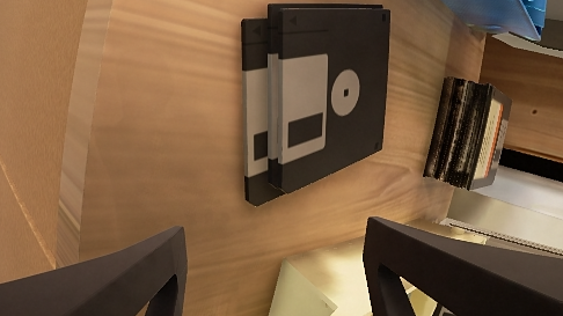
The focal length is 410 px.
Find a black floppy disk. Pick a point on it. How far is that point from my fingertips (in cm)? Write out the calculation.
Where the fingertips would meet: at (275, 244), depth: about 10.9 cm
Black floppy disk: at (351, 89), depth: about 22.7 cm
Ahead = object depth - fingertip depth = 22.7 - 10.9 = 11.8 cm
Right of the fingertips: about 4.8 cm
Down from the fingertips: about -5.0 cm
Total distance = sqrt(ahead^2 + right^2 + down^2) = sqrt(11.8^2 + 4.8^2 + (-5.0)^2) = 13.7 cm
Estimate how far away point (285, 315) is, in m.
0.222
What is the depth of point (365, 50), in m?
0.230
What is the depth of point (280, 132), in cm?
19.6
